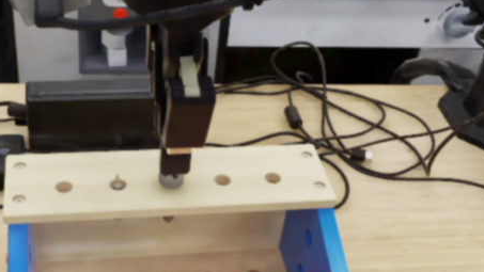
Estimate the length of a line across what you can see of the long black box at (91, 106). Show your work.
Real span ≈ 7.1 cm
Opposite edges: (91, 80), (93, 148)
Span in the image = √((93 - 91)² + (148 - 80)²) = 68 px
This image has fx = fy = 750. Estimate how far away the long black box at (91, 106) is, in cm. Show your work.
Distance from the camera = focal length × real span / span in the image = 750 × 7.1 / 68 = 78.3 cm
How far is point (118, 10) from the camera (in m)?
0.974
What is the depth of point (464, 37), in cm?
110.4
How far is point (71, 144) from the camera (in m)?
0.780
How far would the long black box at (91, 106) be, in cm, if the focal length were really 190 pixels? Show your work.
Distance from the camera = focal length × real span / span in the image = 190 × 7.1 / 68 = 19.8 cm
